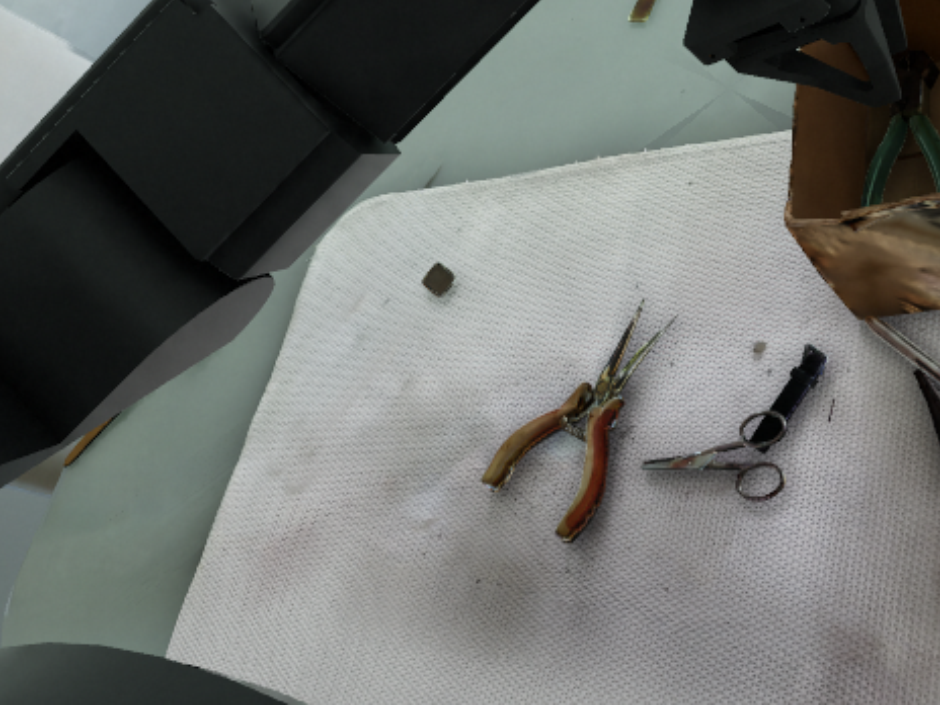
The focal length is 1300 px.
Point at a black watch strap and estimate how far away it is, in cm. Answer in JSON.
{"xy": [815, 367], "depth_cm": 67.9}
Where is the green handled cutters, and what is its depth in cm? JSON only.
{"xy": [922, 67], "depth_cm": 72.1}
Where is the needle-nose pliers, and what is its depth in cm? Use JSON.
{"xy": [580, 515], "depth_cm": 70.6}
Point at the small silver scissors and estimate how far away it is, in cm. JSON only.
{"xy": [703, 458], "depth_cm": 68.9}
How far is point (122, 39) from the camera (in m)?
0.53
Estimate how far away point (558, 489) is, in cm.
74.0
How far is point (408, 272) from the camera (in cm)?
91.6
